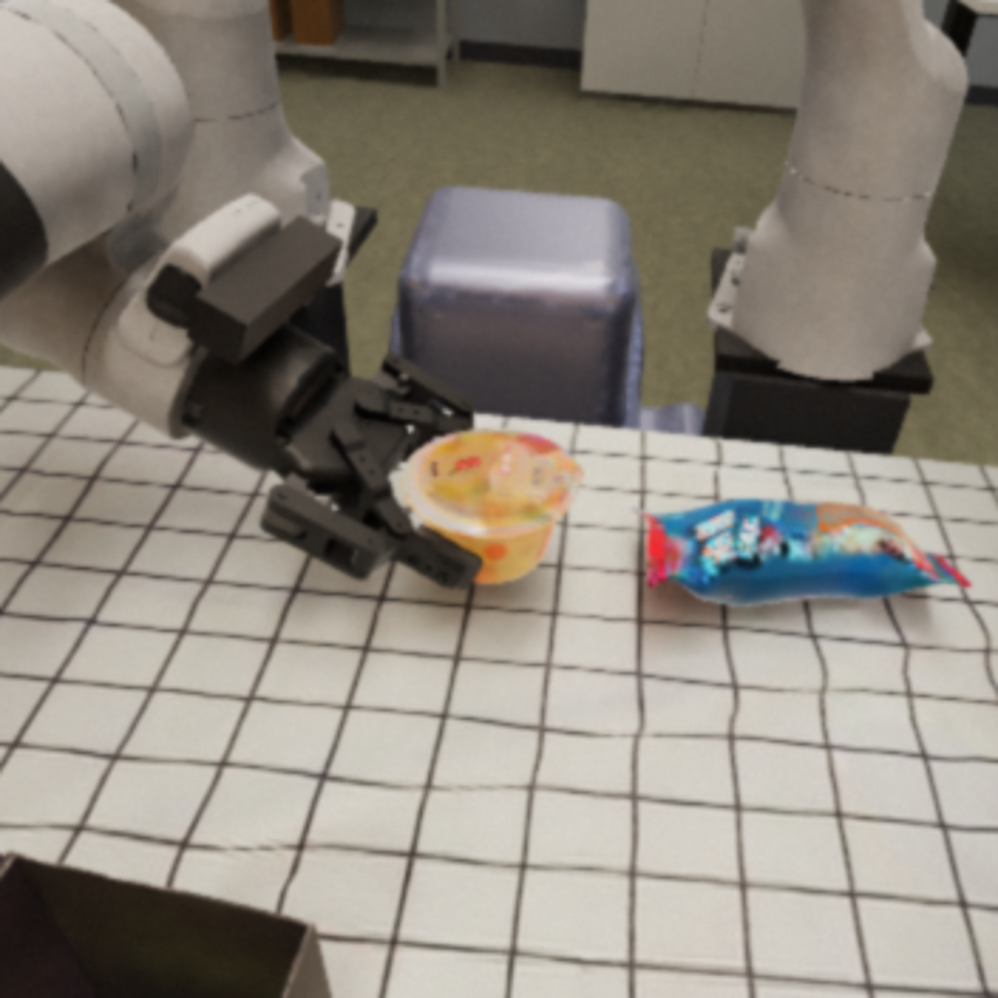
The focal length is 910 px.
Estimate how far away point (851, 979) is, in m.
0.37
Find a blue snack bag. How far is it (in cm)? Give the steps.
Position in the image: (877, 551)
Edge pixels: (799, 499), (805, 597)
Size in pixels = sqrt((805 - 799)**2 + (597 - 499)**2) = 98 px
Physical size ~ 5.6 cm
Depth = focal length * physical size / size in pixels = 910 * 5.6 / 98 = 52.0 cm
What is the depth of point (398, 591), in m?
0.51
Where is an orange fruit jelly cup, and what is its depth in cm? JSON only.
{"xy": [469, 477], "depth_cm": 46.8}
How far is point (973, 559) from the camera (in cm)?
57.1
